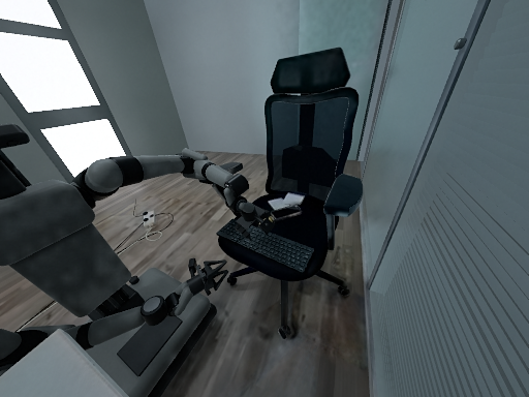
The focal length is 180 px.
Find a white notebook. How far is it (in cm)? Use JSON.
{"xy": [298, 200], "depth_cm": 102.3}
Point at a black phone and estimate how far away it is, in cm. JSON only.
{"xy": [292, 212], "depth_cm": 94.4}
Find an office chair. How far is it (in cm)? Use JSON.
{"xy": [303, 150], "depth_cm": 96.8}
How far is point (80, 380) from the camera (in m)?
0.220
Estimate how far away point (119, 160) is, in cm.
49.6
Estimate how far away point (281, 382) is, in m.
0.745
